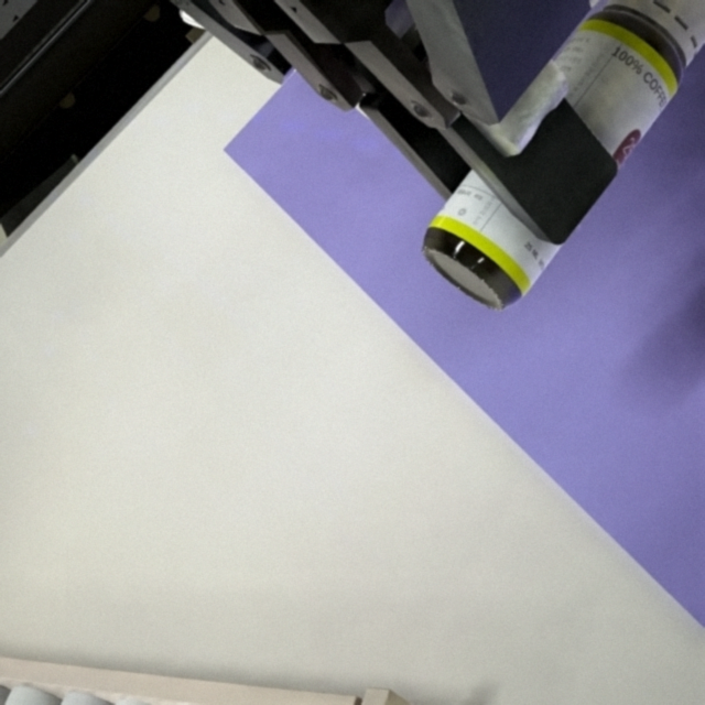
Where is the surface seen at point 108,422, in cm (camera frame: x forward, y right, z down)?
(52.8, -8.3, 2.4)

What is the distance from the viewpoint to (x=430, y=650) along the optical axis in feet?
1.205

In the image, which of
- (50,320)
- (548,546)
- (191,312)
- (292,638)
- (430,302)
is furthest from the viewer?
(50,320)

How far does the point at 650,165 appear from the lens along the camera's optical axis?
0.413 metres

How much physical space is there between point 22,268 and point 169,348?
14.5 cm

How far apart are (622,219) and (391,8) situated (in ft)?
0.513

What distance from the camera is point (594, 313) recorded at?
0.394 m

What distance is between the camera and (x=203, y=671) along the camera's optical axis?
41.8 centimetres

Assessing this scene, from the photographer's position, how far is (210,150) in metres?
0.597

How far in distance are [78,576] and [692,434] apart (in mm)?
218

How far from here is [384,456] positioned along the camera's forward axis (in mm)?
420

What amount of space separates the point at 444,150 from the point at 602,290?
0.313ft

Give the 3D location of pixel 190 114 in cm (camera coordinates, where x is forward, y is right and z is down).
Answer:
(62.8, -6.6, -9.7)

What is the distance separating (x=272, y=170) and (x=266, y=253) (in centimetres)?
4.0

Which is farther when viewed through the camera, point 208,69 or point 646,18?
point 208,69

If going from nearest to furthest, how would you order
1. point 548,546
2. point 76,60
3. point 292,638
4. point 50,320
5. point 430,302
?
1. point 548,546
2. point 292,638
3. point 430,302
4. point 50,320
5. point 76,60

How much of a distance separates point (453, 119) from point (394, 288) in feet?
0.592

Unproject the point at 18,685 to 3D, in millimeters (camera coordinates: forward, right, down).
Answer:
(425, -92, 92)

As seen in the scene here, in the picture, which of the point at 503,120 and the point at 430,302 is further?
the point at 430,302

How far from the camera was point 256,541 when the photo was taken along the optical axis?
0.436 meters

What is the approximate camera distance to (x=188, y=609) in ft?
1.437

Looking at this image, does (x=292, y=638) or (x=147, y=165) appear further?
(x=147, y=165)

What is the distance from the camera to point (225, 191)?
0.570 m
